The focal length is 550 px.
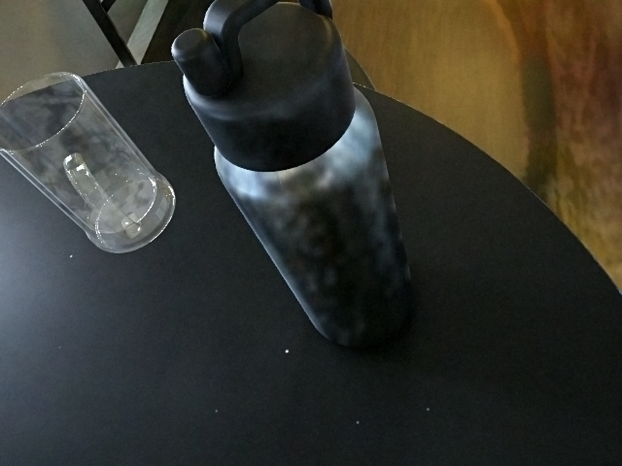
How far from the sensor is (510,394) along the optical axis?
0.38 metres

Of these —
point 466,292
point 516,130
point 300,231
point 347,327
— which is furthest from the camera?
point 516,130

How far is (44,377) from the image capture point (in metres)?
0.48

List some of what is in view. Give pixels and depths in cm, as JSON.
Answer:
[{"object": "clear mug", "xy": [96, 149], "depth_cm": 44.0}, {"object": "metallic water bottle", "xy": [342, 280], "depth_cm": 32.5}]

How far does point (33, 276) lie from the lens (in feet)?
1.79

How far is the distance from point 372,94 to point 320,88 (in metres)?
0.35

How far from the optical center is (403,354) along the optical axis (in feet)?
1.35

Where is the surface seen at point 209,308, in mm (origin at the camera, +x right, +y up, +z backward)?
(-88, -66, -474)

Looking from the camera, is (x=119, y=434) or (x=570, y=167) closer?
(x=119, y=434)

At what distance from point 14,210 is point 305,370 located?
0.40 meters

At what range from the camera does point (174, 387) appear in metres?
0.44

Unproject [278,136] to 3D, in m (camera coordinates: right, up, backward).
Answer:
(-0.014, 0.041, -0.229)

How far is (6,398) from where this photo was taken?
47.8 cm

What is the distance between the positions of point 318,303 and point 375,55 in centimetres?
149.8

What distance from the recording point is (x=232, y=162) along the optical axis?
0.26 meters

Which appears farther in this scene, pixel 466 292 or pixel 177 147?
pixel 177 147

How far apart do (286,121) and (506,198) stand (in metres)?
0.29

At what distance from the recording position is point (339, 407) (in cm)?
40.2
